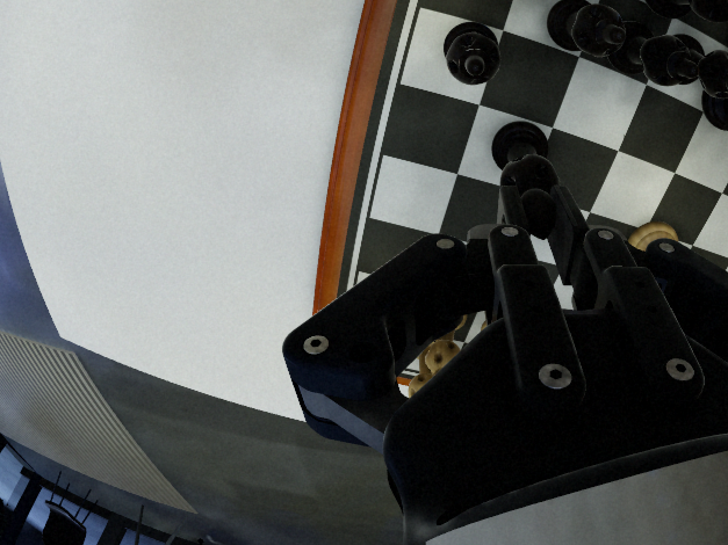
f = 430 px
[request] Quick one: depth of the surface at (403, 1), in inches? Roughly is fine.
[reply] 7
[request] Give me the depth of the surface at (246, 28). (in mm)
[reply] 205
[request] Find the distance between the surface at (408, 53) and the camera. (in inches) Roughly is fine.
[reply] 7
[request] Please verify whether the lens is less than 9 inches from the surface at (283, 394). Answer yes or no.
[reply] no
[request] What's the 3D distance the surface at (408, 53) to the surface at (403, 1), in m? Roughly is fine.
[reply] 0.03
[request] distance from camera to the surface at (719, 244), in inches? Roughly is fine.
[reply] 8
